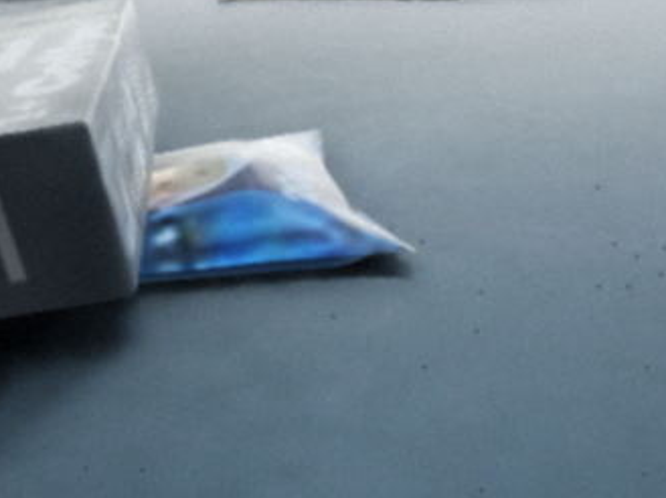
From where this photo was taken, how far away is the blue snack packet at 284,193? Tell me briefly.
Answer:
Roughly 7.4 inches from the viewpoint.
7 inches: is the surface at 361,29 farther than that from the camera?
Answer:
yes
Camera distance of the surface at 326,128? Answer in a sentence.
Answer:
I'd say 10.1 inches.
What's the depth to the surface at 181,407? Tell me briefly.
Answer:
Depth: 5.4 inches.
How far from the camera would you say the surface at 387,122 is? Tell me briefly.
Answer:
Close to 10.1 inches.
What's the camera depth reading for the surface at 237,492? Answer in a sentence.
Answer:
The depth is 4.7 inches.
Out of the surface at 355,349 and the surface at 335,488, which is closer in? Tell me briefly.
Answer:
the surface at 335,488
